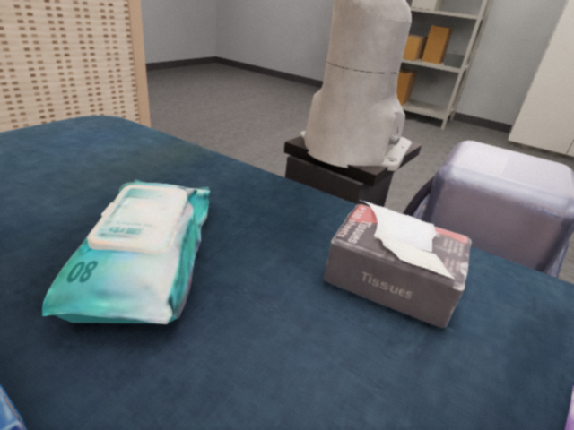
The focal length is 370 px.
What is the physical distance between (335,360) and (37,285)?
0.26 metres

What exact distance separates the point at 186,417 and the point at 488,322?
0.881ft

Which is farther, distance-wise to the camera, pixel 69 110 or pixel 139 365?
pixel 69 110

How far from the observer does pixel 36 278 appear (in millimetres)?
323

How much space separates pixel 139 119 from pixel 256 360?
1.04 m

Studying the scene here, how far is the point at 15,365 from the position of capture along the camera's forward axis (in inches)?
9.91

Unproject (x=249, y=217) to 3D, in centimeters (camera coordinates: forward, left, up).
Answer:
(44.6, 4.5, -0.3)

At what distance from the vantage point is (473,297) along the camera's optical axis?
364 millimetres

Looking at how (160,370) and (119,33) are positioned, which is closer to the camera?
(160,370)

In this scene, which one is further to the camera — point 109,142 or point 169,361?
point 109,142

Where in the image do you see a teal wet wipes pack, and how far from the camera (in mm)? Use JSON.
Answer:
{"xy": [129, 245], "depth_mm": 290}

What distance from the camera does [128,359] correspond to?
0.27m

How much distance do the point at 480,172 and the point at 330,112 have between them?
0.825ft

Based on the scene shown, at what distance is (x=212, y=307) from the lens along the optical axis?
31.6 centimetres

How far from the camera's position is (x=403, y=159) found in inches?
25.01

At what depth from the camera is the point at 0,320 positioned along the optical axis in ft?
0.93

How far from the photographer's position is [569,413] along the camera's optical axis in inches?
10.37

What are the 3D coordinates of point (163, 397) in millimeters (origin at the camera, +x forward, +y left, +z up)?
(244, 81, -120)
